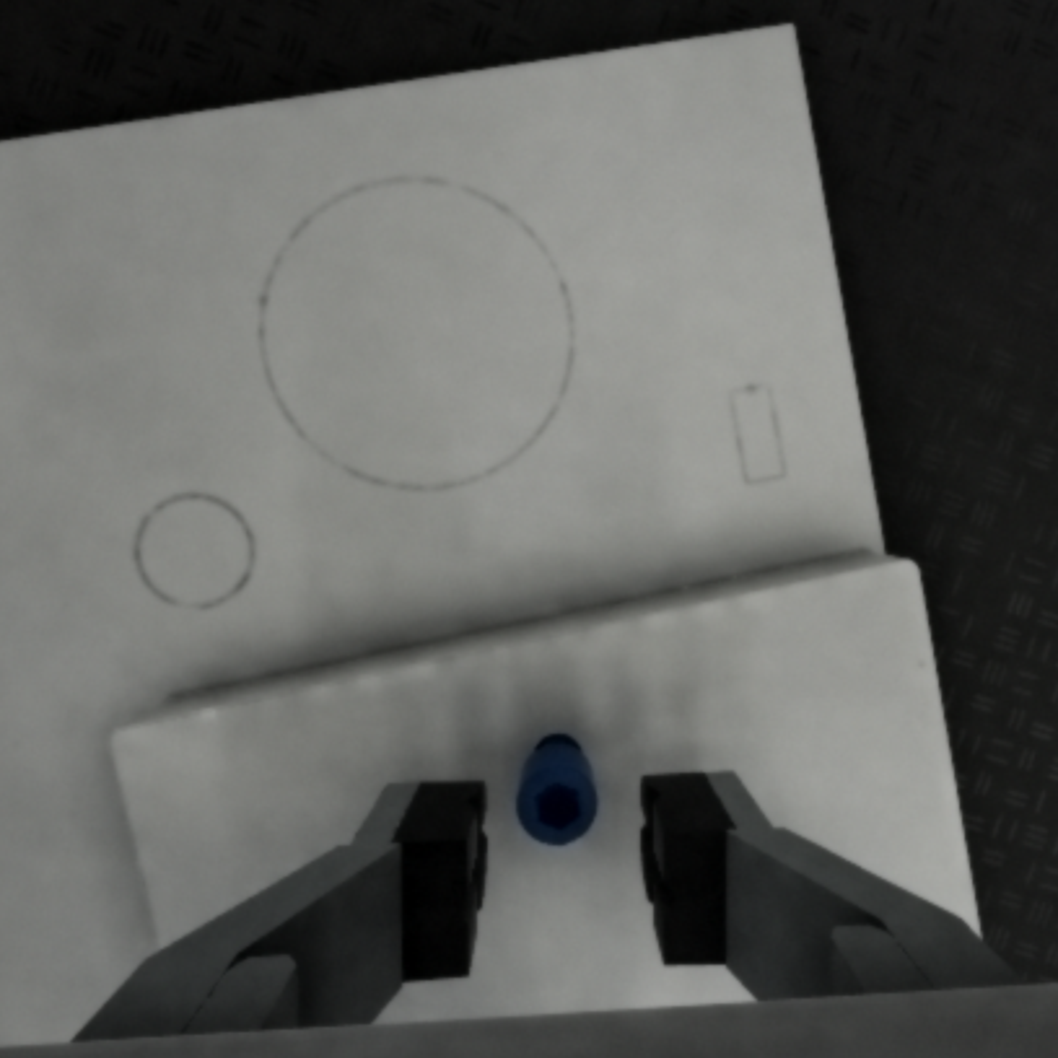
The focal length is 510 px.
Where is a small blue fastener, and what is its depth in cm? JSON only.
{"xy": [564, 779], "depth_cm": 7.9}
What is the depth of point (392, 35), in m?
0.11
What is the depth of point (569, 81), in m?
0.10
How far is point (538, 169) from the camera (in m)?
0.10
